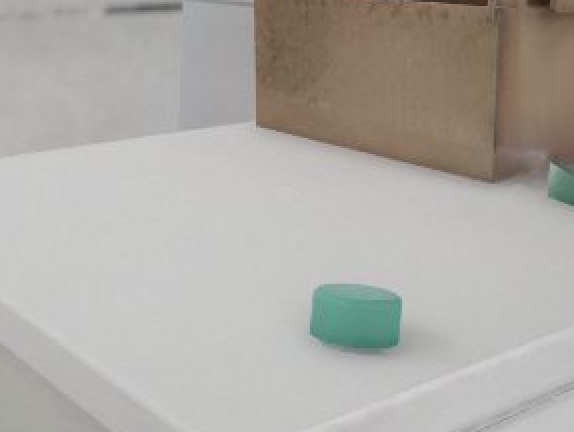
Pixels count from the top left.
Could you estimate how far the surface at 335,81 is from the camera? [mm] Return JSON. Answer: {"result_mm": 711}
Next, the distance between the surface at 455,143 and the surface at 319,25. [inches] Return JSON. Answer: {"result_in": 5.7}
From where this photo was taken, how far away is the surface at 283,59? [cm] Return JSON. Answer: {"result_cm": 74.7}
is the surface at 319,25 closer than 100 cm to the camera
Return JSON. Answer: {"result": true}
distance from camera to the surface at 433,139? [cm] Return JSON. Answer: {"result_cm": 65.7}
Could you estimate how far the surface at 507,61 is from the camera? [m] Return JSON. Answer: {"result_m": 0.616}
